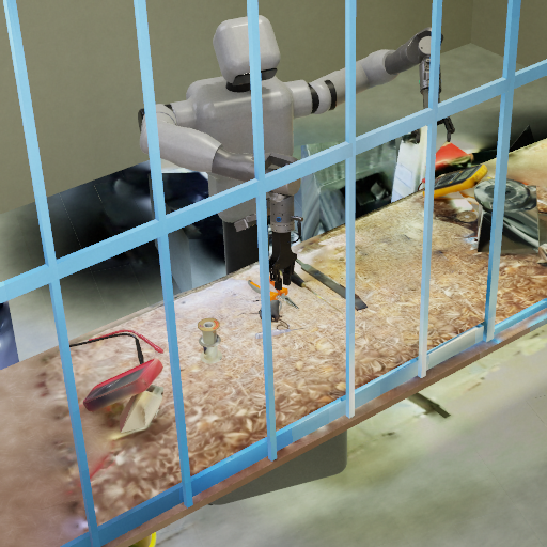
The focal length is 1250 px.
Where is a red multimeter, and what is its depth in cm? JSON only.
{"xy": [134, 413], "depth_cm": 272.8}
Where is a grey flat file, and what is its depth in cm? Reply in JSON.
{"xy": [311, 269], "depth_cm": 321.5}
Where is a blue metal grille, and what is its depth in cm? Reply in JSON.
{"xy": [280, 178], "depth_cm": 227.6}
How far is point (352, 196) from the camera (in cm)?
241.8
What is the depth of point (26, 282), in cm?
201.5
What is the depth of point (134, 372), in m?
2.745
